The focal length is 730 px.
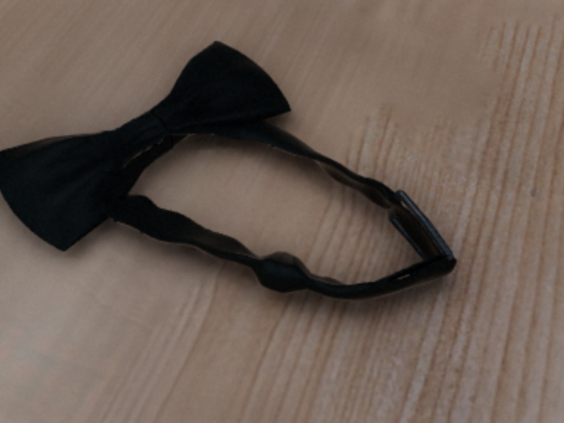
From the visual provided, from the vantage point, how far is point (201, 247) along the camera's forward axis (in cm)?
20.8

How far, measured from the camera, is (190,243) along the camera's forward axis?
0.682 feet

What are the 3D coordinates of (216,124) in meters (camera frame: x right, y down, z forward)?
(-0.021, -0.028, 0.236)

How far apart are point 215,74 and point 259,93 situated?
0.053ft

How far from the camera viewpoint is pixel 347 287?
206 millimetres

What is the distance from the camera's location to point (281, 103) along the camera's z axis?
0.812 ft

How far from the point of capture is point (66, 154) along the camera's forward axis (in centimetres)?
22.0

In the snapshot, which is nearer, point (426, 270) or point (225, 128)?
point (426, 270)

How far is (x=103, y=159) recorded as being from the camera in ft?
0.725

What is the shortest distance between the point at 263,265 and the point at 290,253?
0.014 m

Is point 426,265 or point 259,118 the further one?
point 259,118

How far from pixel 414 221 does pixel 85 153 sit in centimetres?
10.2

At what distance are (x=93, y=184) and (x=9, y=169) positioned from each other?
0.026m

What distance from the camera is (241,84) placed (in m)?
0.246

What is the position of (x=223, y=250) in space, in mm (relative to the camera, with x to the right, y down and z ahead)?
(-17, 11, 211)

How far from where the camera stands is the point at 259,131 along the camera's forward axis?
238mm

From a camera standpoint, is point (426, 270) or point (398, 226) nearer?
point (426, 270)

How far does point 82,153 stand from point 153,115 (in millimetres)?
25

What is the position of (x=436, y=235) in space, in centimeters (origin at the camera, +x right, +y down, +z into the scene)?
(4.6, 0.7, 21.5)

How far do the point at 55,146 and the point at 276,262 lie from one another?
0.248 feet

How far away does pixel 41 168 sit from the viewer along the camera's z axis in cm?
21.8
